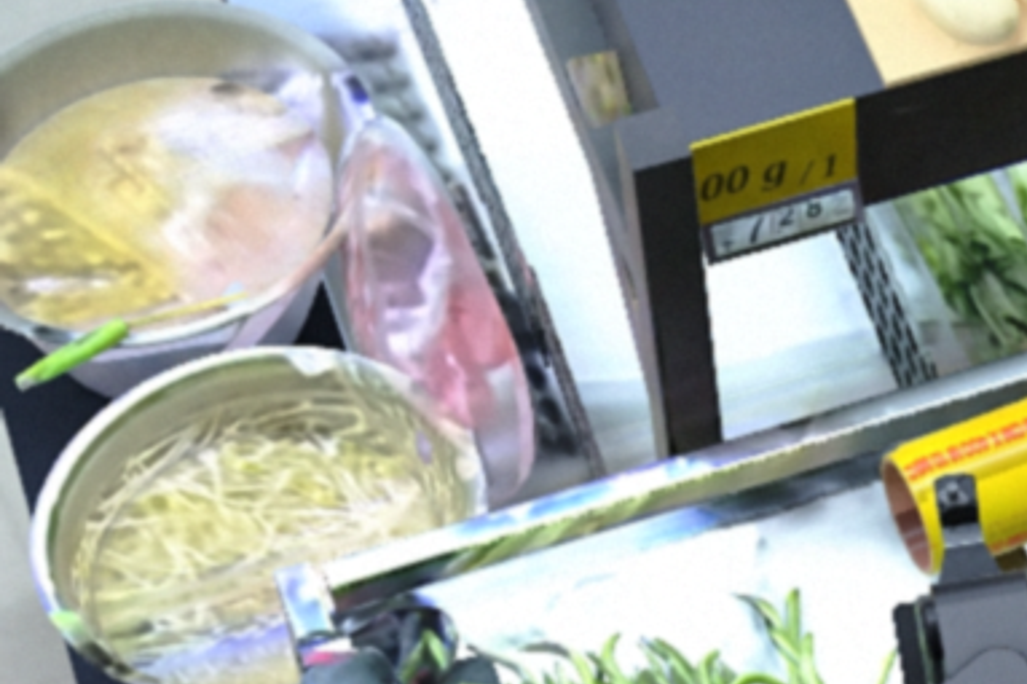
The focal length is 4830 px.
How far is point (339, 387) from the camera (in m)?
3.595
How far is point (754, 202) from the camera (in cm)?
317.5
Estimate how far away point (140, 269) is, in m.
3.723
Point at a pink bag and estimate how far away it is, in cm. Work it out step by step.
Location: (411, 323)
Edge pixels: (357, 343), (490, 286)
Size in pixels = √((490 - 357)² + (343 - 286)²) = 145 px
True size ≈ 11.1 cm
Depth = focal length · true size / size in pixels = 4830 · 11.1 / 145 = 369.7 cm
